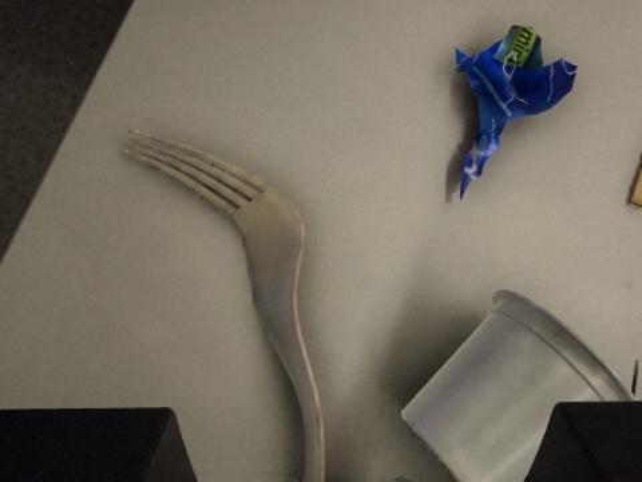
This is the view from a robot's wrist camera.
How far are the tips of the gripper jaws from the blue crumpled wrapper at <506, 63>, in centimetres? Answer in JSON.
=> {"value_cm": 15.0}
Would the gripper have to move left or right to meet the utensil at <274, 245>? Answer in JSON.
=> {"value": "left"}
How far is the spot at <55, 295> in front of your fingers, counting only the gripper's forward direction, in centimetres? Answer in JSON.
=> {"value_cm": 4.6}
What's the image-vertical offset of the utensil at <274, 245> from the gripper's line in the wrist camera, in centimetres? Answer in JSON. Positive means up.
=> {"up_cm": 4.4}
